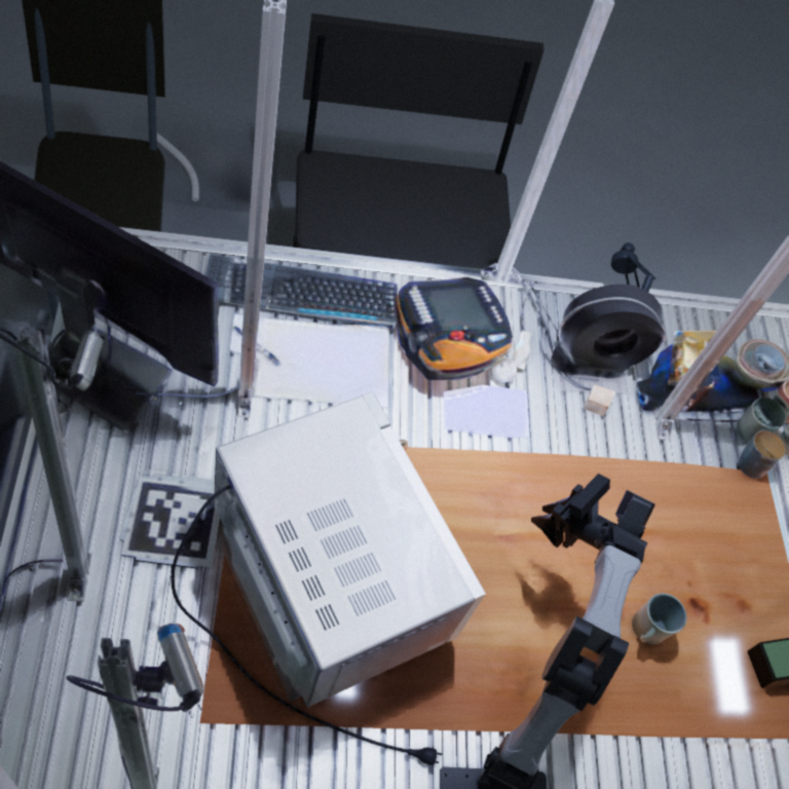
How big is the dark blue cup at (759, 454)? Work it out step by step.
Actual size ≈ 11.1 cm
Endpoints: (744, 473), (777, 435)
Size in pixels = √((777 - 744)² + (473 - 435)²) = 50 px
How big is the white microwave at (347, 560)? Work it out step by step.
Actual size ≈ 48.3 cm
Endpoints: (283, 423), (396, 665)
Size in pixels = √((396 - 283)² + (665 - 423)²) = 267 px
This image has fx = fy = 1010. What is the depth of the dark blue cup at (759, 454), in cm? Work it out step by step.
Distance from the camera = focal length · actual size / size in pixels = 1010 · 11.1 / 50 = 224.2 cm
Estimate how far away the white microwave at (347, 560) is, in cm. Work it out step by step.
Distance from the camera = focal length · actual size / size in pixels = 1010 · 48.3 / 267 = 182.7 cm
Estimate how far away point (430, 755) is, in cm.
184.1
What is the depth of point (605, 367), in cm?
237.8
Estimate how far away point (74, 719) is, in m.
1.797
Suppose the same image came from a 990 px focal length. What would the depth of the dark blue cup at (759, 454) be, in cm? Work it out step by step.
Distance from the camera = focal length · actual size / size in pixels = 990 · 11.1 / 50 = 219.8 cm
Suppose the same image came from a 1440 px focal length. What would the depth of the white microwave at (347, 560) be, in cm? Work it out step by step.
Distance from the camera = focal length · actual size / size in pixels = 1440 · 48.3 / 267 = 260.5 cm
